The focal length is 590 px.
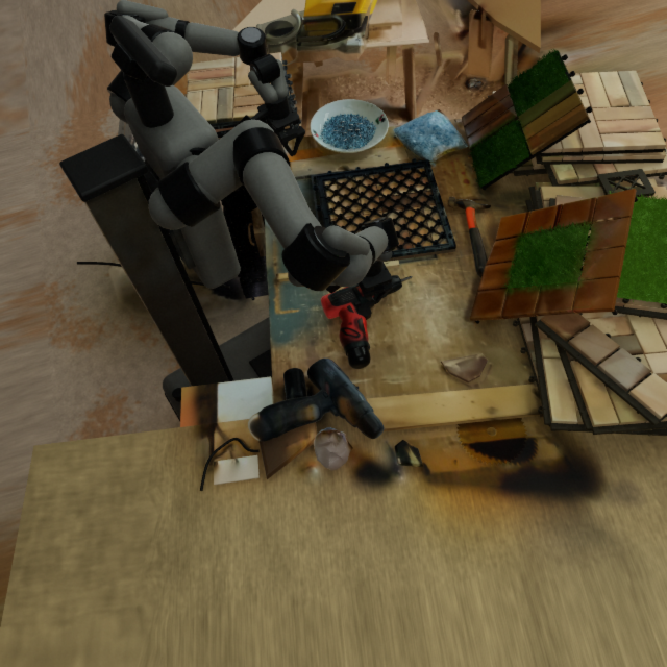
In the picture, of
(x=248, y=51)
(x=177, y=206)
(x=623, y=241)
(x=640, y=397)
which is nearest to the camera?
(x=177, y=206)

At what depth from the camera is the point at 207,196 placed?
100.8 centimetres

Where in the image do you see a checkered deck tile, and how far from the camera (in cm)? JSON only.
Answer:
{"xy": [552, 116], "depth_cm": 146.5}

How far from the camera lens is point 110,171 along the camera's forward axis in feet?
3.440

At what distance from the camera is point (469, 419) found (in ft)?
4.020

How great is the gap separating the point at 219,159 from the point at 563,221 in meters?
0.790

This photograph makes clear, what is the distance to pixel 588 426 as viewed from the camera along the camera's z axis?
1130 mm

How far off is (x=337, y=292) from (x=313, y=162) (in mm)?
501

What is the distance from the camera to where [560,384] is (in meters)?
1.202

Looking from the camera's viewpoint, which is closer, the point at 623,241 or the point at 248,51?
the point at 623,241

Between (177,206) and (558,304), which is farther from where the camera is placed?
(558,304)

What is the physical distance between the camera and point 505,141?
155.8cm

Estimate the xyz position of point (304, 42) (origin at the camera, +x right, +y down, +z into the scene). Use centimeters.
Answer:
(-11.5, -116.6, 237.2)

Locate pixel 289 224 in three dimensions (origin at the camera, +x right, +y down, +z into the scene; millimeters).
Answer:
(-66, -162, 884)

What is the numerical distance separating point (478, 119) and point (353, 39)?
95.3cm

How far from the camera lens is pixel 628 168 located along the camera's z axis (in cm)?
149.0

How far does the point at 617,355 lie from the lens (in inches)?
46.42

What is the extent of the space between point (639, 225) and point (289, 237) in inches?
35.10
